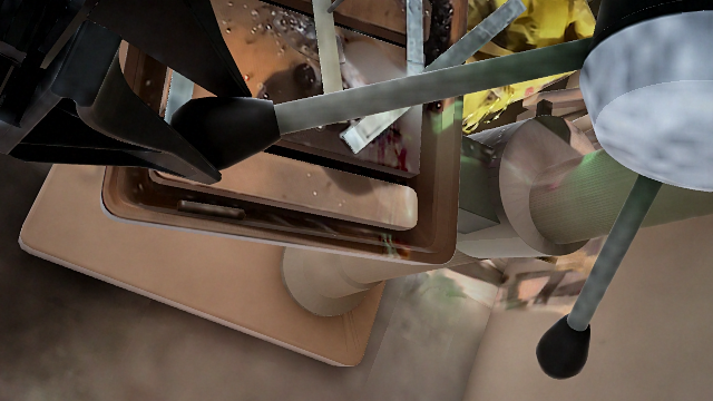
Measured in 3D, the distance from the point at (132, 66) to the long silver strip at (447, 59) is 32.0 centimetres.
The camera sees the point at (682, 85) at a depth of 27.9 centimetres.
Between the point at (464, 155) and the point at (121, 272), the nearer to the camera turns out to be the point at (464, 155).
